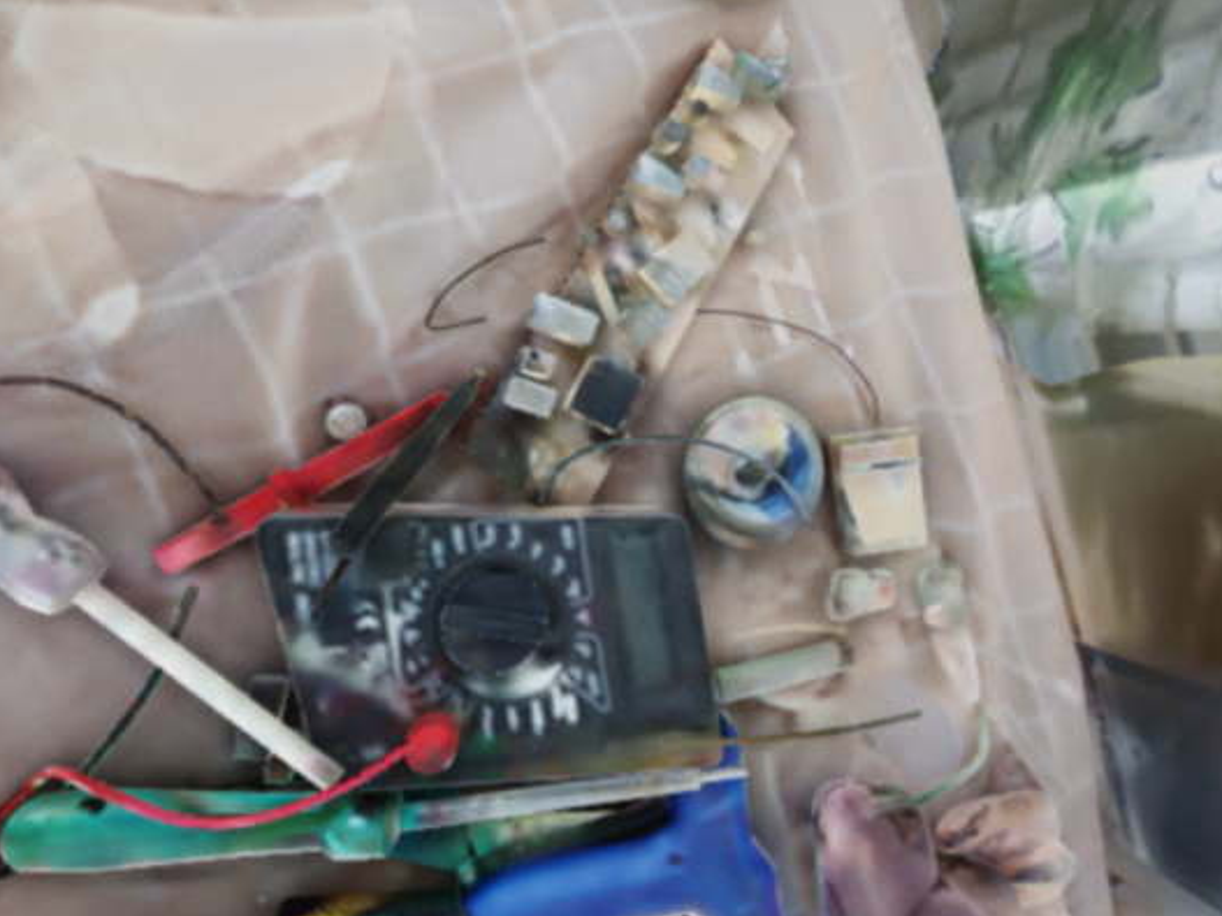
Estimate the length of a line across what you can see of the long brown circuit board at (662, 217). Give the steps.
Real size ≈ 16.7 cm
Endpoints: (513, 489), (751, 57)
Apparent size = √((751 - 513)² + (489 - 57)²) = 493 px
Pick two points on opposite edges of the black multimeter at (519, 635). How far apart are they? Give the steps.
Real size ≈ 11.6 cm
Endpoints: (285, 651), (702, 623)
Apparent size = √((702 - 285)² + (651 - 623)²) = 418 px
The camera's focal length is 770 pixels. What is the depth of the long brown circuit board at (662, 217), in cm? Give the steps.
Distance from the camera = focal length · real size / apparent size = 770 · 16.7 / 493 = 26.1 cm
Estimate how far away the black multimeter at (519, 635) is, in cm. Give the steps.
Distance from the camera = focal length · real size / apparent size = 770 · 11.6 / 418 = 21.4 cm
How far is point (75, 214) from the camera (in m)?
0.217
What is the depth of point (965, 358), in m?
0.318
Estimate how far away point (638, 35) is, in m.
0.276
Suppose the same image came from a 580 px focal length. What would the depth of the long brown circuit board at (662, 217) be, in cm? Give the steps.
Distance from the camera = focal length · real size / apparent size = 580 · 16.7 / 493 = 19.6 cm
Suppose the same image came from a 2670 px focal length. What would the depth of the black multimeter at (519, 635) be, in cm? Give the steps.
Distance from the camera = focal length · real size / apparent size = 2670 · 11.6 / 418 = 74.1 cm
